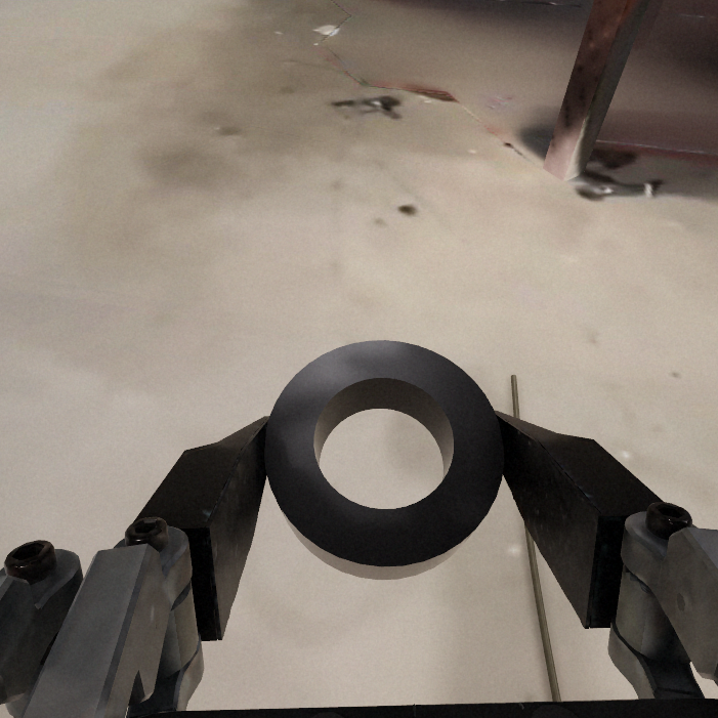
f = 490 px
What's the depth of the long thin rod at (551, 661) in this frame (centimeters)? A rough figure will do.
35 centimeters
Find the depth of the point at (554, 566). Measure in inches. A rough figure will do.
4 inches
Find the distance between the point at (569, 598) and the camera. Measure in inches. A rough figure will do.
3 inches
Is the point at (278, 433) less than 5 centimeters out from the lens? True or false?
False
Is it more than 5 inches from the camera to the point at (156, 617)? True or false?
False
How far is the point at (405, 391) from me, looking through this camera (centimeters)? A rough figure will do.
13 centimeters
